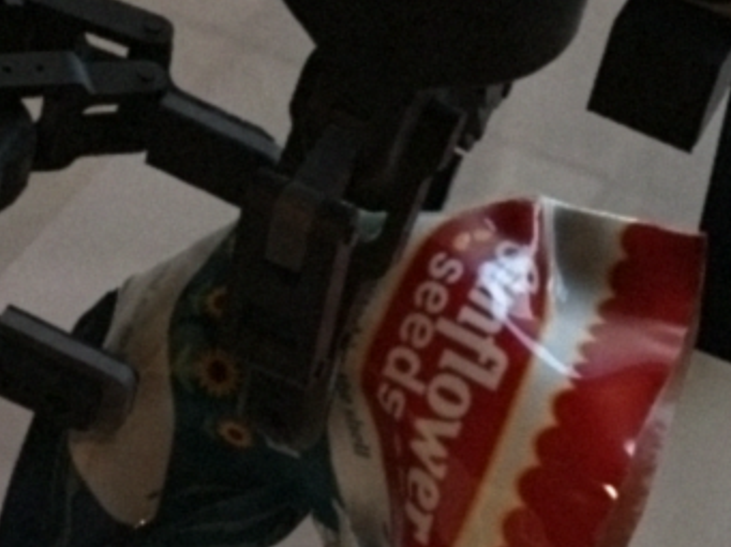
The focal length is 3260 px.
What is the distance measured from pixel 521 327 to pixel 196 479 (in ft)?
0.356

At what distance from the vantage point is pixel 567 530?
0.789 metres

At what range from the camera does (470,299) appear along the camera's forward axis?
80.8 centimetres

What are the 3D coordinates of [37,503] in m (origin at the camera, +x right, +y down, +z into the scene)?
(-0.087, 0.061, 0.868)

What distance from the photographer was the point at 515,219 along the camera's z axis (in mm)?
834

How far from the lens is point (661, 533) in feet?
3.271

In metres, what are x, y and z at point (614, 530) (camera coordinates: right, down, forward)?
(0.062, 0.064, 0.812)

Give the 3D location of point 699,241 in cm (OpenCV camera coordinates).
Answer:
(8.6, -0.8, 83.4)

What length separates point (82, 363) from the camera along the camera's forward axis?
813 mm

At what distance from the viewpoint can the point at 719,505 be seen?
100.9cm

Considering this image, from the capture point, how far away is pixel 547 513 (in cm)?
79.0

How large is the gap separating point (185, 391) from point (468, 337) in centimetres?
8.3

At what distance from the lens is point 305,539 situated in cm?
97.9

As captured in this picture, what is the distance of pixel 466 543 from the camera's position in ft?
2.610
